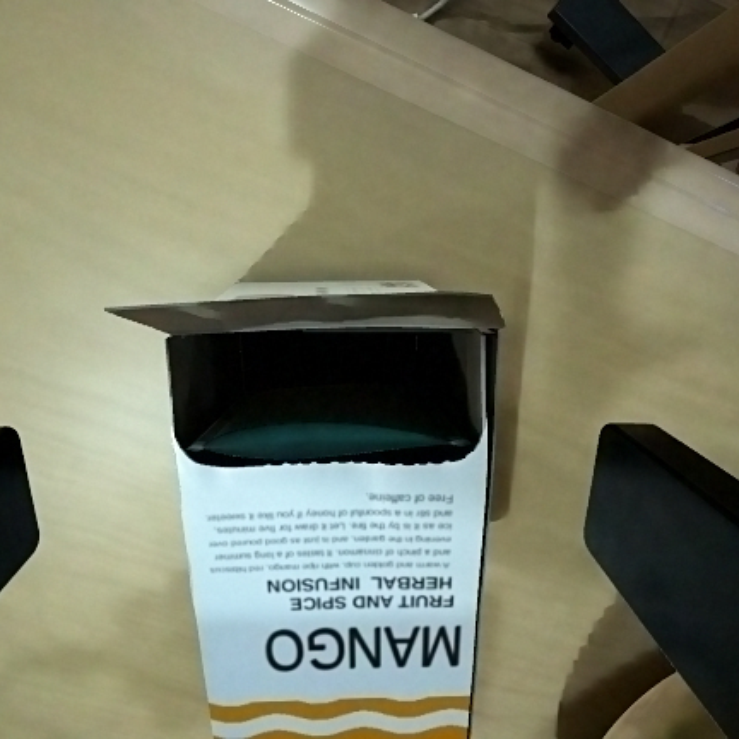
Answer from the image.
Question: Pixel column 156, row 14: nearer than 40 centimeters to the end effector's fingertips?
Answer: Yep

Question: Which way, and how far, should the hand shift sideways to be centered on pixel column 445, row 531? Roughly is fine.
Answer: Taken left-right from the claw, pixel column 445, row 531 is located 3 centimeters to the right.

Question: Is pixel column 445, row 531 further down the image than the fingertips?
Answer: Yep.

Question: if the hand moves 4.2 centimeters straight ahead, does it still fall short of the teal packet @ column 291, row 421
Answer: Nope

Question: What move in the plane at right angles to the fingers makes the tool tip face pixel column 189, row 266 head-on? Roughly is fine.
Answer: The horizontal and vertical correction to target pixel column 189, row 266 is 5 centimeters to the left and 2 centimeters up.

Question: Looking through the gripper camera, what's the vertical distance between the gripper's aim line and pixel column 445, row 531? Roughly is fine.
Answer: To bring the jaws onto pixel column 445, row 531 vertically in the wrist view, the gripper should travel 3 centimeters down.

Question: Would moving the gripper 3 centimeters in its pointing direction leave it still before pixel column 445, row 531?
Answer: Nope

